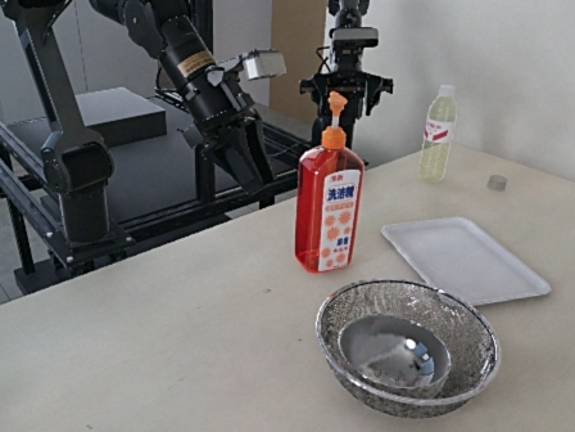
Tell me the distance between the white tray seen at (461, 253) and the spot at (542, 369). [inches] Digits only.
11.1
I need the actual distance from the silver mesh strainer bowl seen at (460, 400) to the drink bottle seen at (442, 133), not the on-screen one. [inches] Digits only.
28.8
What distance is there between the orange soap bottle seen at (335, 181) and the spot at (244, 166)? [inches] Digits only.
9.5
